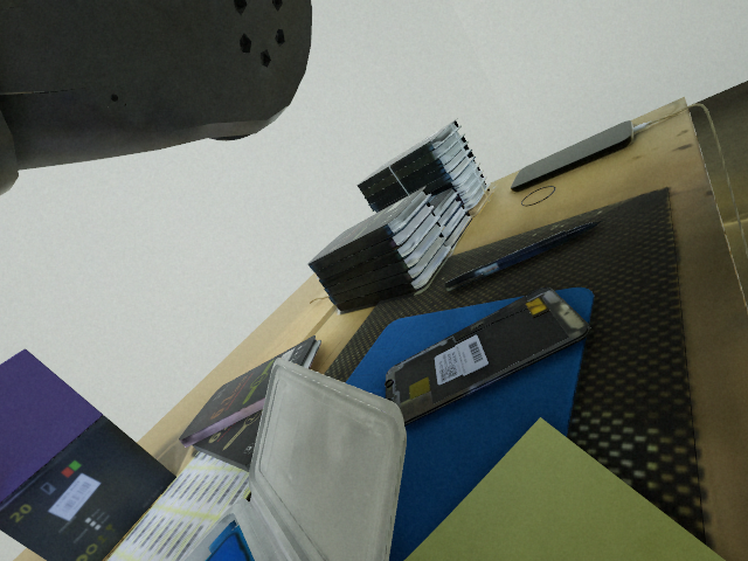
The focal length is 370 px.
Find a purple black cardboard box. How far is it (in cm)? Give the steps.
Location: (99, 504)
Endpoints: (44, 466), (123, 536)
Size in the image = √((123 − 44)² + (536 − 466)²) = 106 px
True size ≈ 9.8 cm
Depth = focal length × true size / size in the image = 370 × 9.8 / 106 = 34.2 cm
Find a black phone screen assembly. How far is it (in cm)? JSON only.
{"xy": [535, 325], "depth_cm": 24.4}
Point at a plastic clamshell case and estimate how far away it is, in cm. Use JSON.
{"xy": [351, 452], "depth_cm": 17.4}
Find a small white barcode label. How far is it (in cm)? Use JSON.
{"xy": [475, 360], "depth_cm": 24.7}
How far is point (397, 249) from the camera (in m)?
0.404
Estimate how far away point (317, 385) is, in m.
0.220
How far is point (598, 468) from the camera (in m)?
0.142
